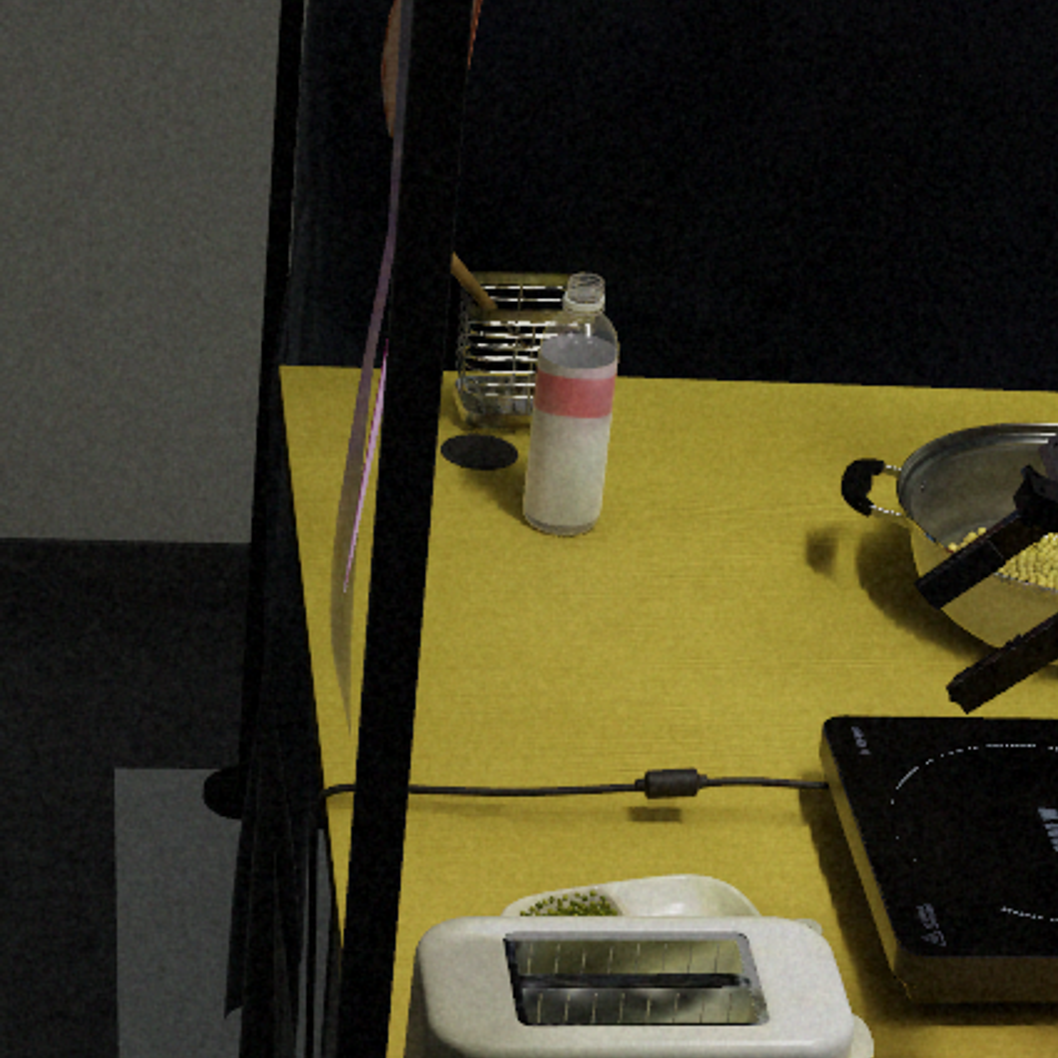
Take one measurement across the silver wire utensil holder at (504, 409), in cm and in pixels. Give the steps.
Physical span ≈ 12.9 cm
Edges: (505, 427), (517, 271)
Apparent span = √((517 - 505)² + (427 - 271)²) = 156 px
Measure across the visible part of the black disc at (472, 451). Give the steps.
Physical span ≈ 6.0 cm
Edges: (441, 451), (517, 451)
Apparent span = 517 - 441 = 76 px
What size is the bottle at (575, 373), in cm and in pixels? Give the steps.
Physical span ≈ 19.9 cm
Edges: (558, 534), (587, 274)
Apparent span = √((587 - 558)² + (534 - 274)²) = 262 px
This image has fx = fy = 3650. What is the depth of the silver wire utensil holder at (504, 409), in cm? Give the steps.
Distance from the camera = focal length × physical span / apparent span = 3650 × 12.9 / 156 = 301.8 cm
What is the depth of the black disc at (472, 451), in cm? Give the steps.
Distance from the camera = focal length × physical span / apparent span = 3650 × 6.0 / 76 = 288.2 cm
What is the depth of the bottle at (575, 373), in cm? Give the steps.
Distance from the camera = focal length × physical span / apparent span = 3650 × 19.9 / 262 = 277.2 cm
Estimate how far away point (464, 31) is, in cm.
130.1
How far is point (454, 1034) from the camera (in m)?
1.89
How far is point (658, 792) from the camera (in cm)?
239.2
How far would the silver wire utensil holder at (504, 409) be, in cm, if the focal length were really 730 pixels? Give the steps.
Distance from the camera = focal length × physical span / apparent span = 730 × 12.9 / 156 = 60.4 cm
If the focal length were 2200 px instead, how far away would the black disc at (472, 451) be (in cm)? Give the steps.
Distance from the camera = focal length × physical span / apparent span = 2200 × 6.0 / 76 = 173.7 cm
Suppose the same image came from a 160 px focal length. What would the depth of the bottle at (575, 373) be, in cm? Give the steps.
Distance from the camera = focal length × physical span / apparent span = 160 × 19.9 / 262 = 12.2 cm
